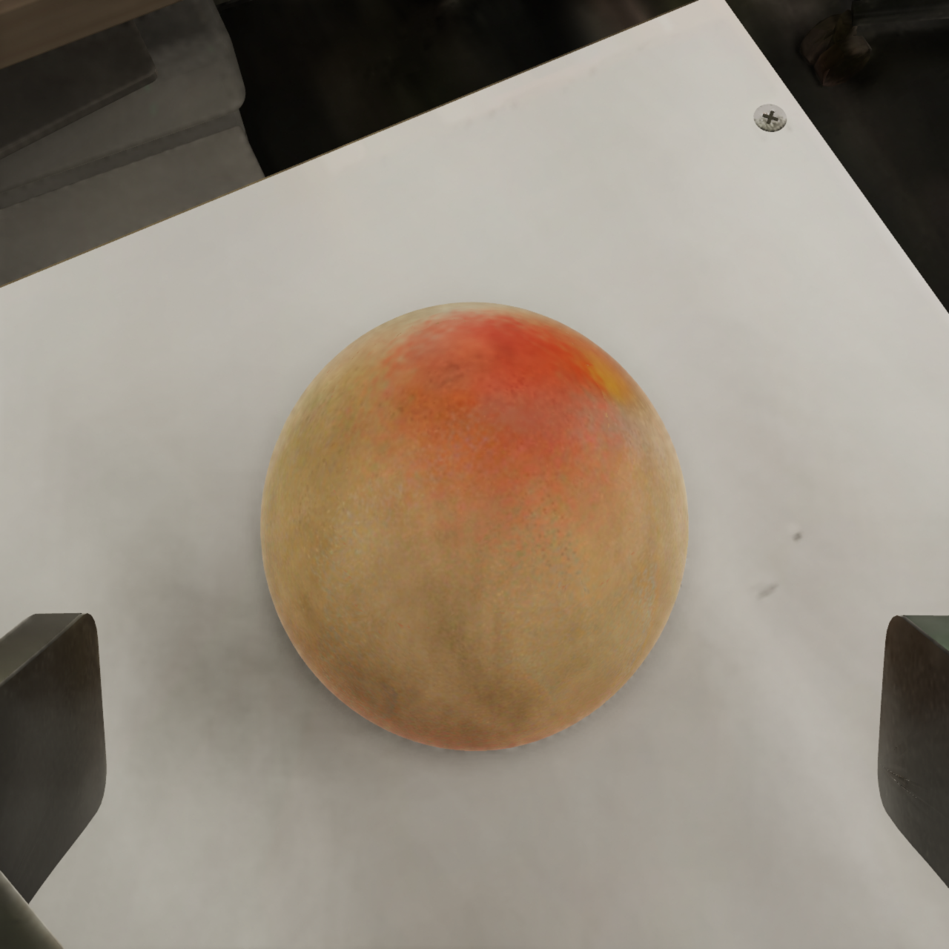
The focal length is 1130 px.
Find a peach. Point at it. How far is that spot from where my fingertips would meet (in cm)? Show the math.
Where the fingertips would meet: pixel (490, 664), depth ≈ 13.7 cm
Peach: pixel (507, 488), depth ≈ 15.8 cm
Forward = object depth − fingertip depth = 15.8 − 13.7 = 2.1 cm
Right of the fingertips ≈ 0.3 cm
Down from the fingertips ≈ -2.1 cm
Straight-line distance = √(forward² + right² + down²) = √(2.1² + 0.3² + (-2.1)²) = 3.0 cm
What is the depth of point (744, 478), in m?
0.239
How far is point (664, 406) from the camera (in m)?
0.244
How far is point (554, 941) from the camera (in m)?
0.208
